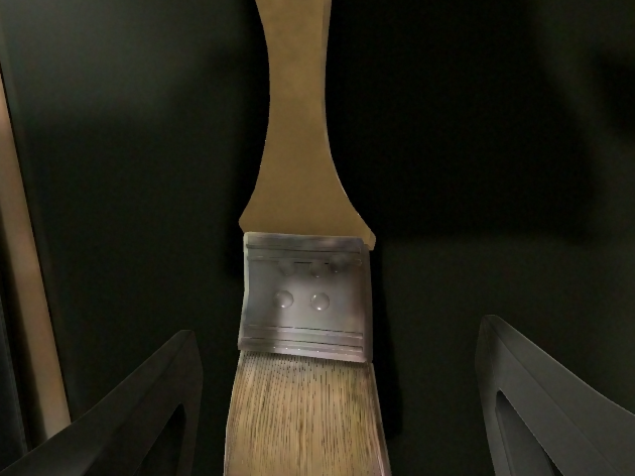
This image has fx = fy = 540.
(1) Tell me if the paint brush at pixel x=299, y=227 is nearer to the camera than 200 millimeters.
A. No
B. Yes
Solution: B
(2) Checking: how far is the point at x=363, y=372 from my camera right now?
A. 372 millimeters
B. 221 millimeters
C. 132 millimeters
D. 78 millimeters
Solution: C
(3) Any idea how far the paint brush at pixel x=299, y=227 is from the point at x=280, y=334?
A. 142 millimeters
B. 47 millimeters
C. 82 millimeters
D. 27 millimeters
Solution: D
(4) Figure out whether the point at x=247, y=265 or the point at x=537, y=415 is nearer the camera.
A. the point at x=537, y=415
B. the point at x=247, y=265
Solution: A
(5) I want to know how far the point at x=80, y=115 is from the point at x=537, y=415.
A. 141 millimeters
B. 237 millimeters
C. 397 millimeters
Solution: A
